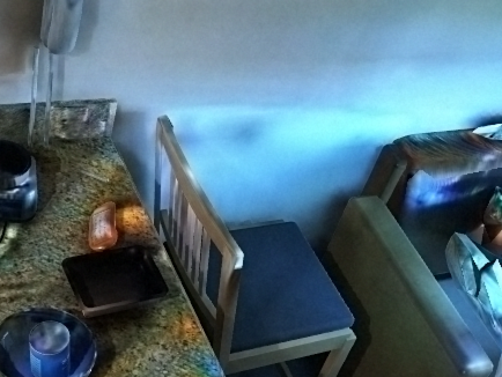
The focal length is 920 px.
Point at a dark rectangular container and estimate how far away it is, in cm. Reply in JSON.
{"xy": [103, 273], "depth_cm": 193.7}
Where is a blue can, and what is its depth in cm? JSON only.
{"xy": [50, 340], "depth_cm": 164.6}
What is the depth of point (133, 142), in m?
2.320
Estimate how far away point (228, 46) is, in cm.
221.5
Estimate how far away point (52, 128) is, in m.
2.151
